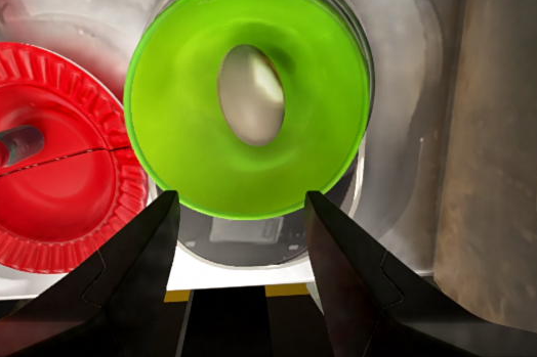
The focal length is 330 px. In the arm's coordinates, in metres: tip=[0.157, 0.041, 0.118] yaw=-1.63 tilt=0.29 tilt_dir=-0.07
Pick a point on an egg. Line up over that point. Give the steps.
Egg: at (248, 120)
Spot straight below the gripper: (240, 139)
Error right in the picture ≈ 0.004 m
Error up in the picture ≈ 0.018 m
Picture right, in the arm's axes = (cos(yaw), sin(yaw)) = (cos(-1.63), sin(-1.63)) = (-0.059, -0.998)
Picture up, in the arm's axes = (-sin(yaw), cos(yaw)) = (0.998, -0.059)
Move = error right · picture right + error up · picture up = 0.004 · (-0.059, -0.998) + 0.018 · (0.998, -0.059) = (0.018, -0.005) m
Target = tip + move = (0.157, 0.041) + (0.018, -0.005) = (0.175, 0.036) m
Distance to move = √(0.018² + (-0.005)²) = 0.019 m
Lined up to begin with (within 0.02 m)? 0.019 < 0.02, so yes
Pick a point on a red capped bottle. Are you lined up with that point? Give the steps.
Red capped bottle: at (29, 139)
Spot straight below the gripper: (240, 139)
Error right in the picture ≈ -0.149 m
Error up in the picture ≈ -0.003 m
Picture right, in the arm's axes = (cos(yaw), sin(yaw)) = (cos(-1.63), sin(-1.63)) = (-0.059, -0.998)
Picture up, in the arm's axes = (-sin(yaw), cos(yaw)) = (0.998, -0.059)
Move = error right · picture right + error up · picture up = -0.149 · (-0.059, -0.998) + (-0.003) · (0.998, -0.059) = (0.006, 0.149) m
Target = tip + move = (0.157, 0.041) + (0.006, 0.149) = (0.163, 0.190) m
Distance to move = √(0.006² + 0.149²) = 0.149 m
Lined up (within 0.02 m)? 0.149 ≥ 0.02, so no
